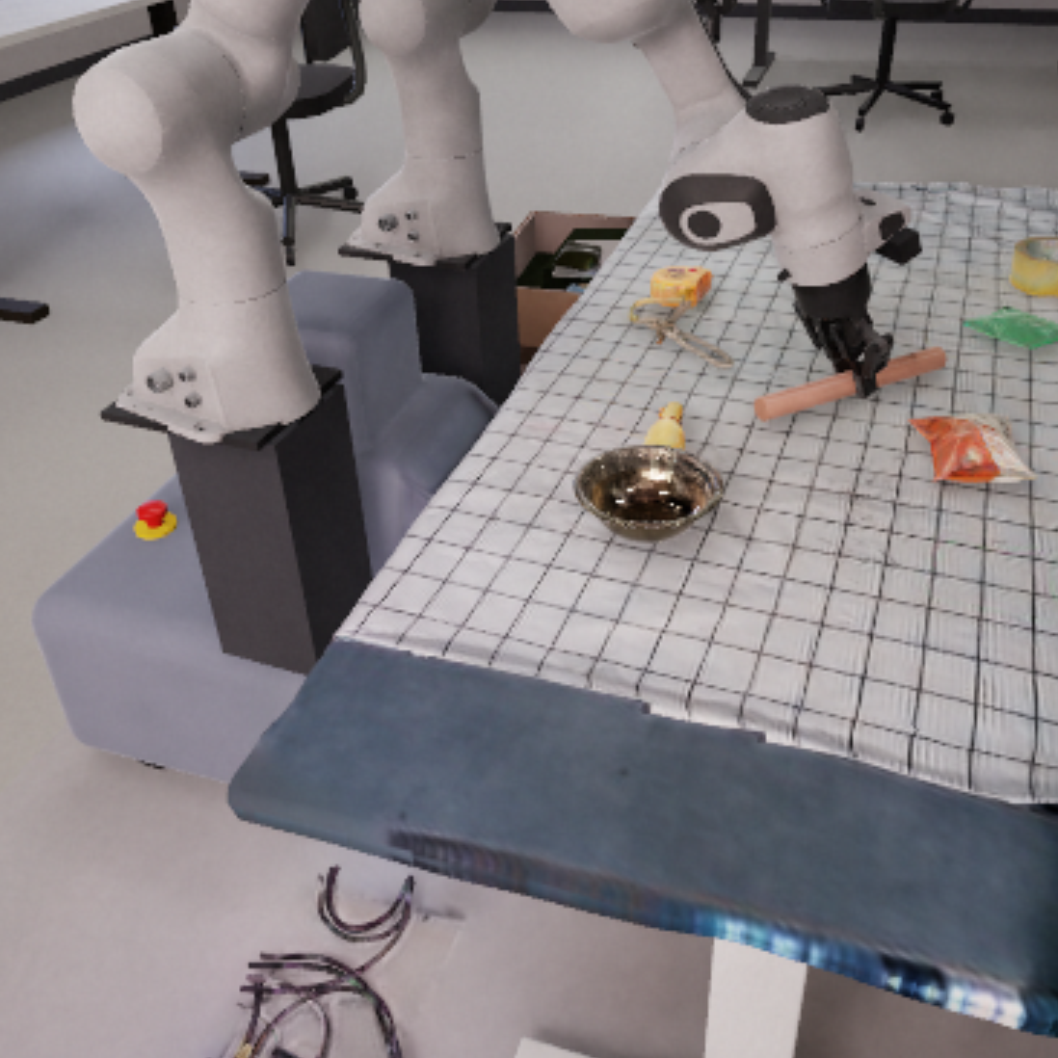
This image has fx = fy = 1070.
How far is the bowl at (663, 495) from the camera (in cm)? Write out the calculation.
Real size ≈ 12.7 cm
Edges: (575, 494), (721, 494)
Size in the image = 721 - 575 = 146 px
Distance from the camera = focal length · real size / size in the image = 1070 · 12.7 / 146 = 93.1 cm
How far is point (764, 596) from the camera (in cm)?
87.7
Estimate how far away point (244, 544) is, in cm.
120.8
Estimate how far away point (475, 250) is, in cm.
152.4
